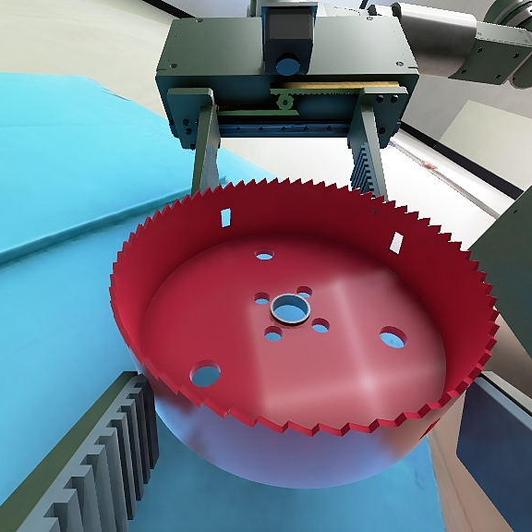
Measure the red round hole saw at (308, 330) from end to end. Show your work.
Actual span ~ 11.4 cm
Edges: (165, 206), (427, 433)
Apparent span = sqrt((427 - 165)**2 + (433 - 206)**2) = 347 px
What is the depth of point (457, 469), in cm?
20.0
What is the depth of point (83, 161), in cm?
25.6
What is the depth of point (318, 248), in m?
0.152
